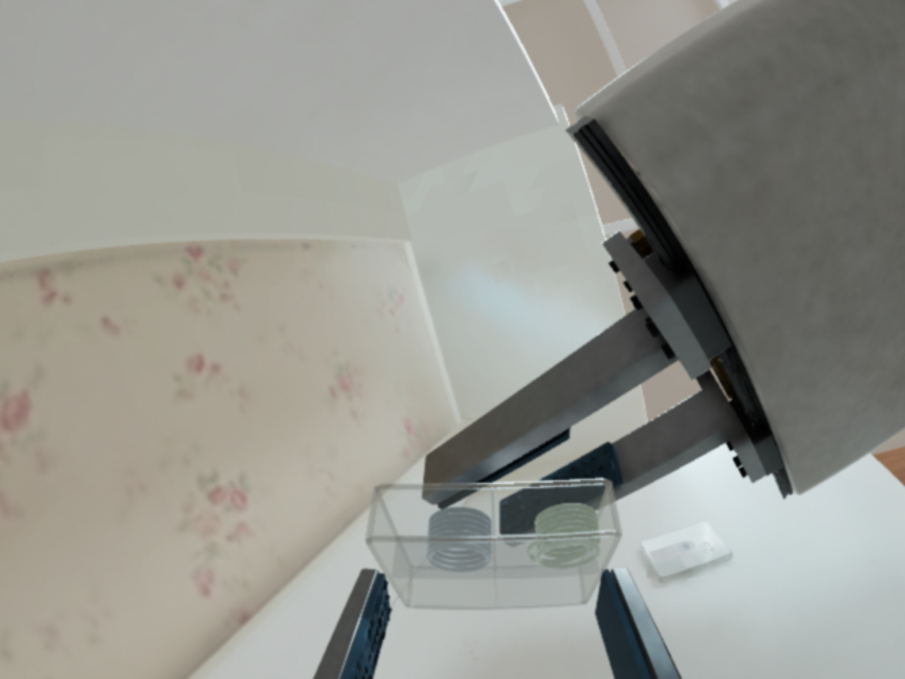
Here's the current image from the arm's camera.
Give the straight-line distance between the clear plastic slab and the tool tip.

The gap is 29.6 centimetres.

